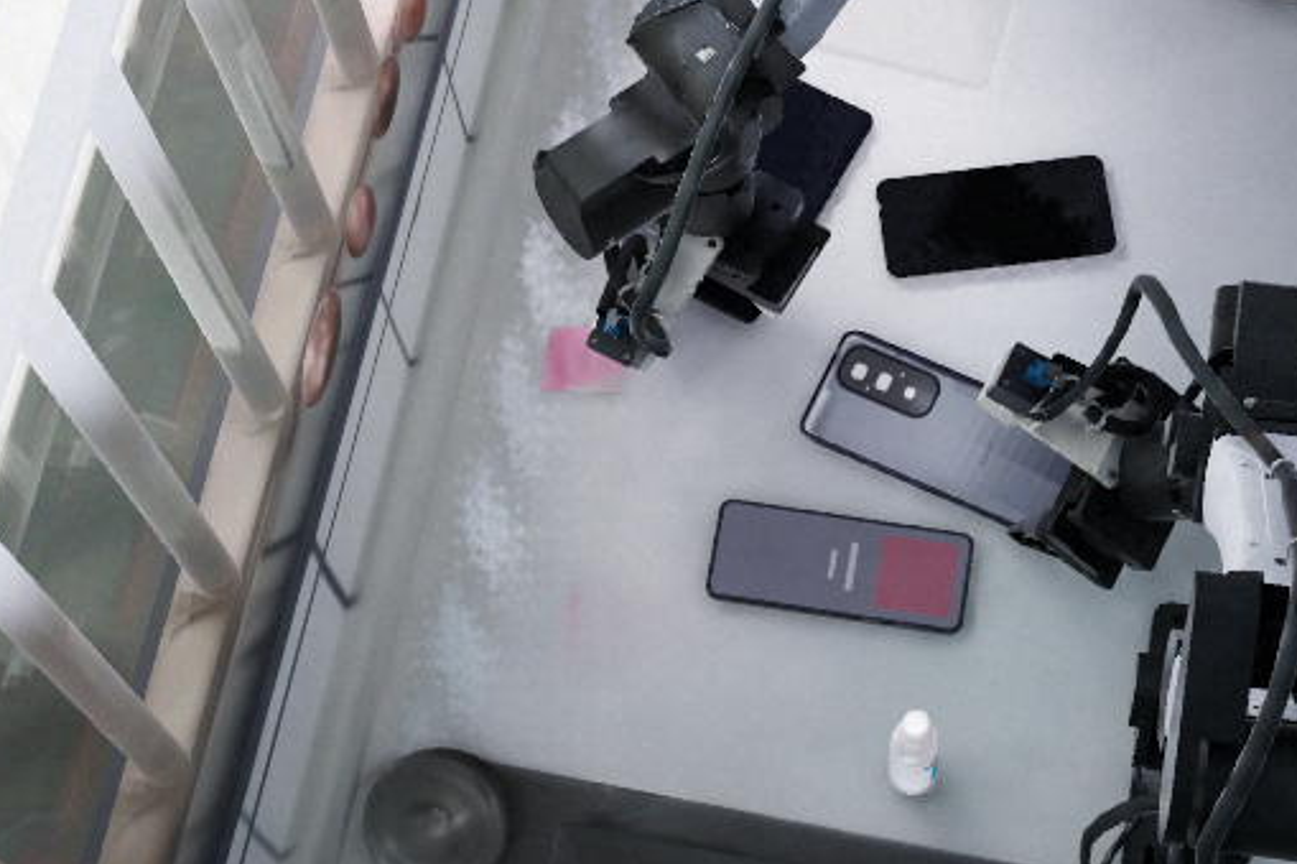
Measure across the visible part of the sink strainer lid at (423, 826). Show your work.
True span ~ 8.7 cm
Edge pixels: (369, 853), (504, 786)
Apparent span = sqrt((504 - 369)**2 + (853 - 786)**2) = 151 px
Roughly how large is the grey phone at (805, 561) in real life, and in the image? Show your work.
True span ~ 15.6 cm
Edge pixels: (712, 548), (967, 585)
Apparent span = sqrt((967 - 712)**2 + (585 - 548)**2) = 258 px
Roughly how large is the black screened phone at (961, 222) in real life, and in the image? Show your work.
True span ~ 14.6 cm
Edge pixels: (879, 232), (1110, 205)
Apparent span = sqrt((1110 - 879)**2 + (232 - 205)**2) = 233 px
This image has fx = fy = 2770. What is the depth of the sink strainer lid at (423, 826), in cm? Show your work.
Depth = focal length * true span / apparent span = 2770 * 8.7 / 151 = 159.6 cm
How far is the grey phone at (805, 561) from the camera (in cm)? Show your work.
Depth = focal length * true span / apparent span = 2770 * 15.6 / 258 = 167.5 cm
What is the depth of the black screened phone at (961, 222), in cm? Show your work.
Depth = focal length * true span / apparent span = 2770 * 14.6 / 233 = 173.6 cm
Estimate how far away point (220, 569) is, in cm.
141.1
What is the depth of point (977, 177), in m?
1.743
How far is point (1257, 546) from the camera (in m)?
1.290
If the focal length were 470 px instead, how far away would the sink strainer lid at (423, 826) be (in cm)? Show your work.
Depth = focal length * true span / apparent span = 470 * 8.7 / 151 = 27.1 cm
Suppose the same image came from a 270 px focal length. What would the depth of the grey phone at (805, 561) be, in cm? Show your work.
Depth = focal length * true span / apparent span = 270 * 15.6 / 258 = 16.3 cm
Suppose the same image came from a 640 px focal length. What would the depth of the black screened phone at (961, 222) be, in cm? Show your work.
Depth = focal length * true span / apparent span = 640 * 14.6 / 233 = 40.1 cm
